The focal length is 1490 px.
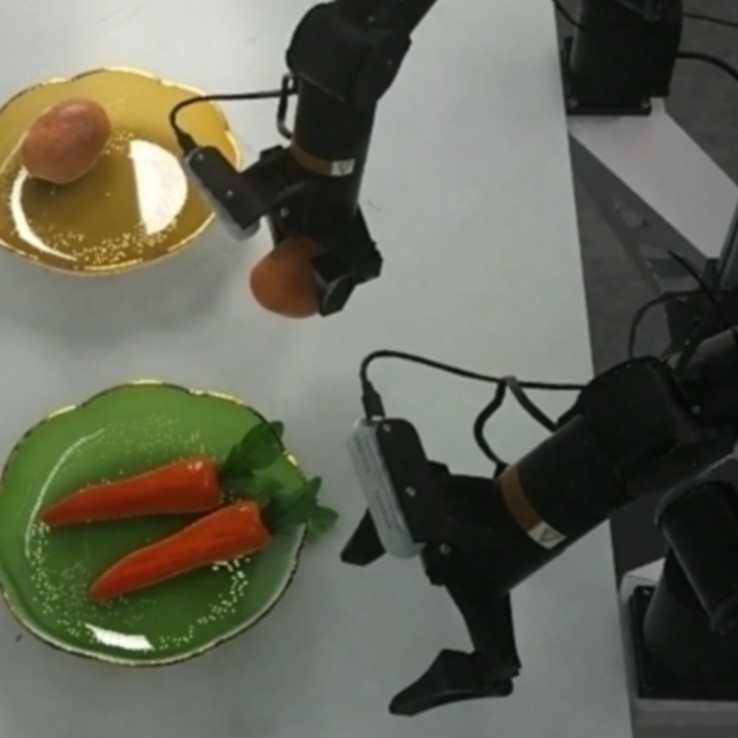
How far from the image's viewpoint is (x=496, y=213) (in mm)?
1360

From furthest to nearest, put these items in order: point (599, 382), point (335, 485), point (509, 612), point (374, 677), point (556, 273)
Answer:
point (556, 273) → point (335, 485) → point (374, 677) → point (509, 612) → point (599, 382)

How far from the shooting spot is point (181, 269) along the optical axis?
131.4cm

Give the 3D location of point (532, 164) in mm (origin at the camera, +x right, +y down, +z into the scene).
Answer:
(151, -189, 1396)

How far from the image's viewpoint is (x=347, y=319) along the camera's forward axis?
50.59 inches

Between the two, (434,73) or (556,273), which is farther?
(434,73)

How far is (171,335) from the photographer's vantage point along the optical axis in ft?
4.17

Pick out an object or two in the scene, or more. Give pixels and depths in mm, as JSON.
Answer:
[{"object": "orange carrot", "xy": [168, 558], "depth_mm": 1110}, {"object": "orange-brown potato", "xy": [67, 130], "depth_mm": 1330}]

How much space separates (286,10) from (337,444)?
1.731 feet

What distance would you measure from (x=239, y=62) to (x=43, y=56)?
0.643ft

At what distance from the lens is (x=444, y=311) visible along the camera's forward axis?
1.29 m

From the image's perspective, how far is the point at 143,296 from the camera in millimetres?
1295

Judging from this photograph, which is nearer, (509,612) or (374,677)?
(509,612)

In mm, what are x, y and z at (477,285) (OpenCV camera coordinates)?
(94, -73, 1310)

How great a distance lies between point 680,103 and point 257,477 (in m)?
1.57

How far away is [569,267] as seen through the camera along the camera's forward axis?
1.32 metres

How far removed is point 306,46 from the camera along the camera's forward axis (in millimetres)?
1023

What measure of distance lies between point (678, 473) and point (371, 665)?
358mm
